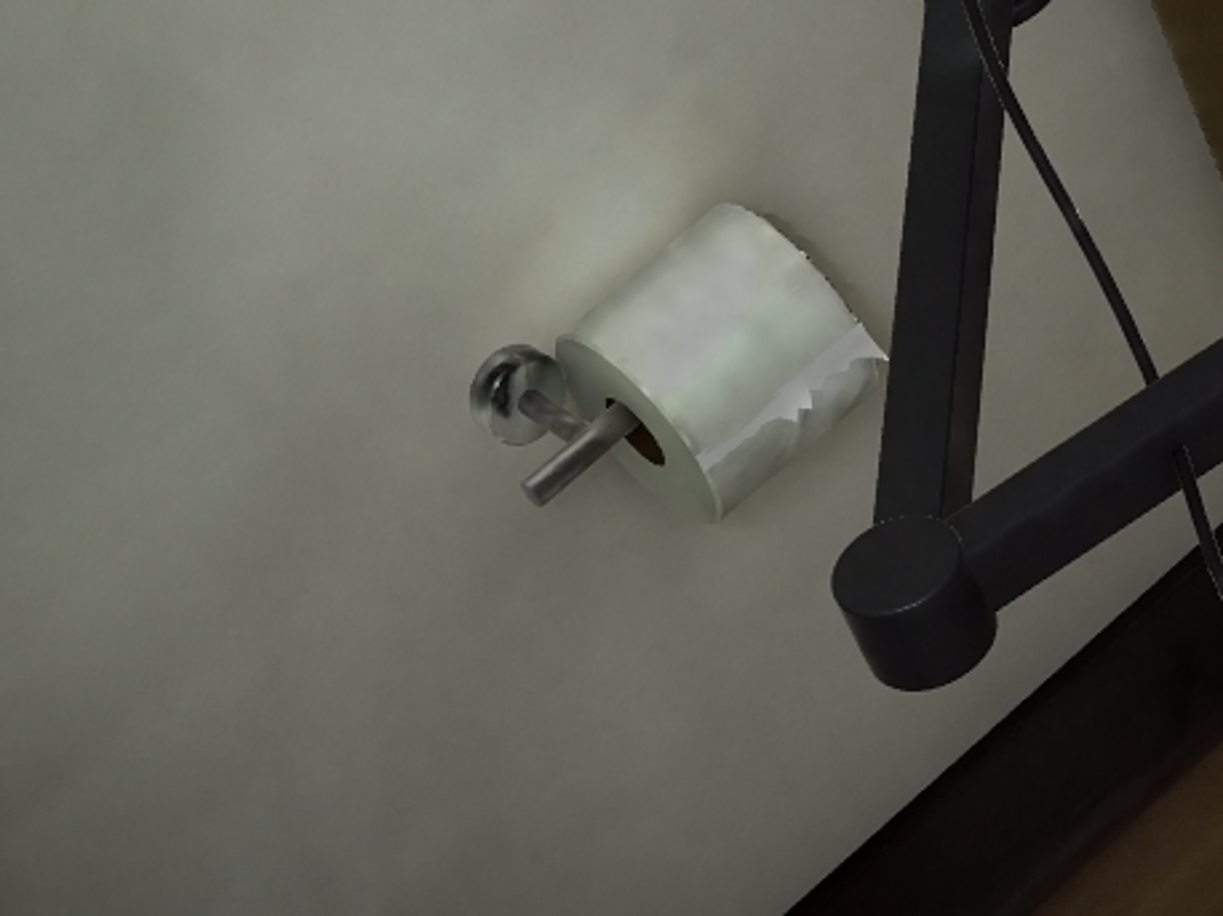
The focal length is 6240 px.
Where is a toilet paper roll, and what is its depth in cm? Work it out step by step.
Location: (682, 345)
Opposite edges: (640, 270), (795, 456)
Span in pixels = √((795 - 640)² + (456 - 270)²) = 242 px
True span ≈ 11.8 cm
Depth = focal length × true span / span in pixels = 6240 × 11.8 / 242 = 304.3 cm
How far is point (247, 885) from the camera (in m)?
3.074
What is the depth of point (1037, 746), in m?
3.369
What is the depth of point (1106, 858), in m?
3.421
